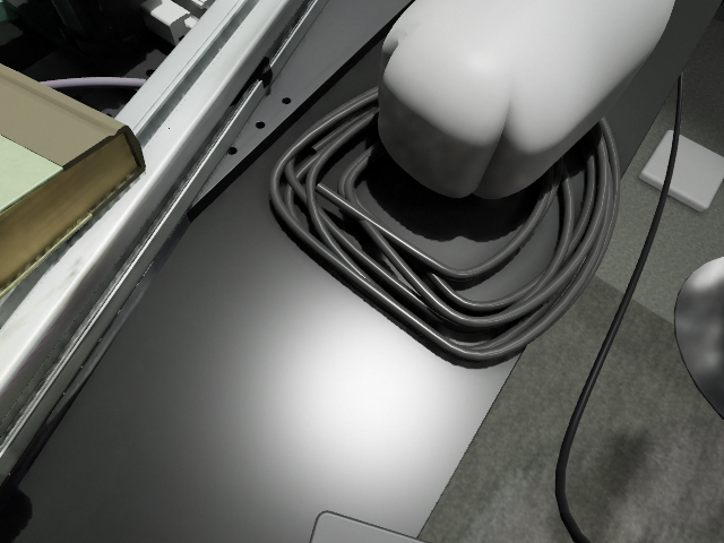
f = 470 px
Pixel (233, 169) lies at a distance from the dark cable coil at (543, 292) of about 18 cm.
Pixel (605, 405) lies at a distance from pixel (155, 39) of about 127 cm.
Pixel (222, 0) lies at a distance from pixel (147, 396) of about 22 cm.
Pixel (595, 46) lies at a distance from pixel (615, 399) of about 122 cm.
